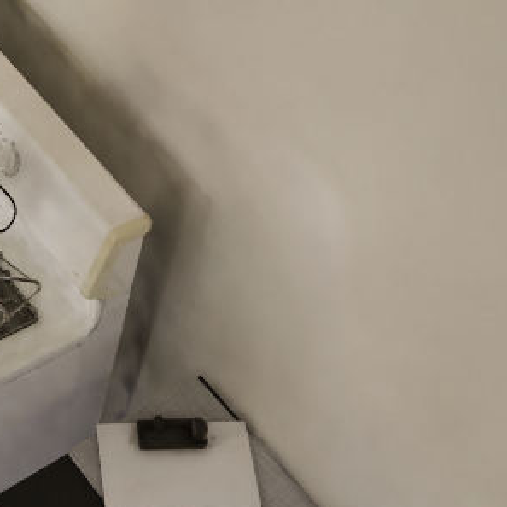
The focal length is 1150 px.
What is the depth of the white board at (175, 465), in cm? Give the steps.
True span ≈ 29.6 cm
Endpoints: (100, 468), (252, 463)
Span in the image = sqrt((252 - 100)^2 + (468 - 463)^2) = 152 px
Distance = focal length * true span / span in the image = 1150 * 29.6 / 152 = 223.9 cm
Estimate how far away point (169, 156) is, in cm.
210.2
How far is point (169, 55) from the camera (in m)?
1.969
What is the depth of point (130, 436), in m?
2.214
